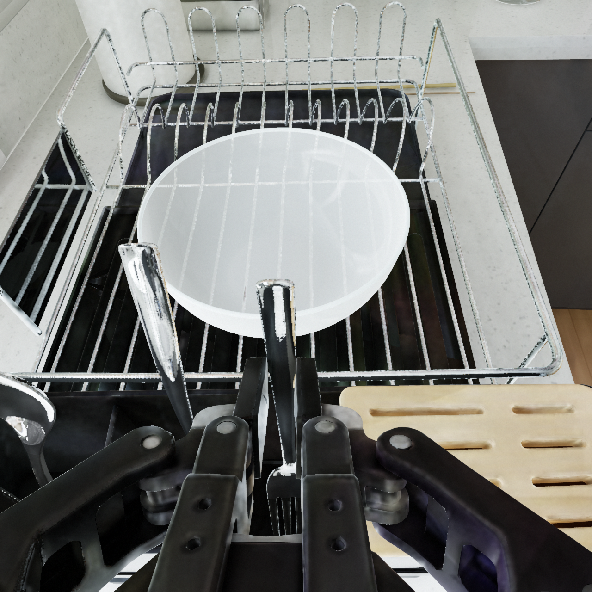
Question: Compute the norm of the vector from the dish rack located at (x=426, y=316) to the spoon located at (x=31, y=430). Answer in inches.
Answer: 10.7 inches

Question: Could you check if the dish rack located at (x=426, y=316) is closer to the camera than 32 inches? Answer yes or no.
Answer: Yes

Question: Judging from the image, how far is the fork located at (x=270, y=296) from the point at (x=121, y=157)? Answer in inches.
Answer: 13.3 inches

